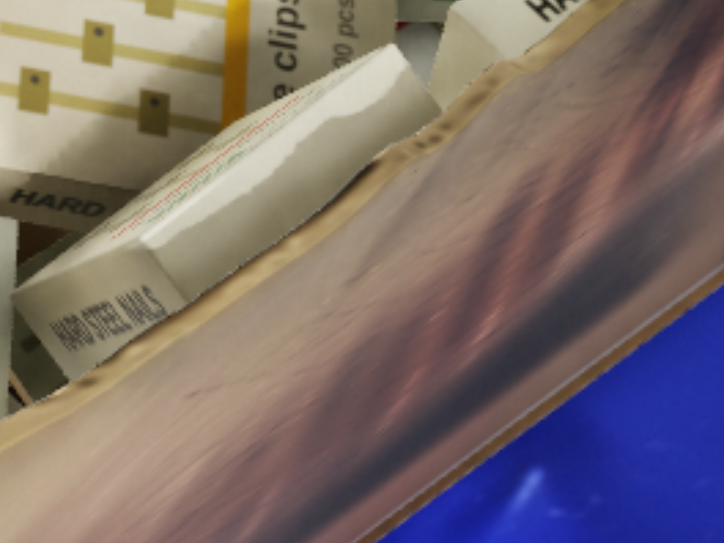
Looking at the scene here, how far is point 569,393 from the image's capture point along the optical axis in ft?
2.724

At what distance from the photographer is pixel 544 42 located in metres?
0.647

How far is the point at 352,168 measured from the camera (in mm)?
664

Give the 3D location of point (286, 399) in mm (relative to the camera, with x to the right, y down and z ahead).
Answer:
(-14, 24, 683)

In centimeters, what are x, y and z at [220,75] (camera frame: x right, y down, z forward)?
(-3.0, -4.1, 76.4)

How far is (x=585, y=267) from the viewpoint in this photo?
30.46 inches

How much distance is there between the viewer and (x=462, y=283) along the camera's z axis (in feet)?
2.347

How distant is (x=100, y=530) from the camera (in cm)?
65.8

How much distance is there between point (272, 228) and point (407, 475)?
147mm

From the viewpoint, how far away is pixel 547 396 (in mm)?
827

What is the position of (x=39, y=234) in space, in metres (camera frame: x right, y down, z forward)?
(-0.073, -0.008, 0.832)

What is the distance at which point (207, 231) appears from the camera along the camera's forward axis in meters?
0.653

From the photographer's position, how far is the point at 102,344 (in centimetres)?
70.3

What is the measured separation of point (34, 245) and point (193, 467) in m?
0.170
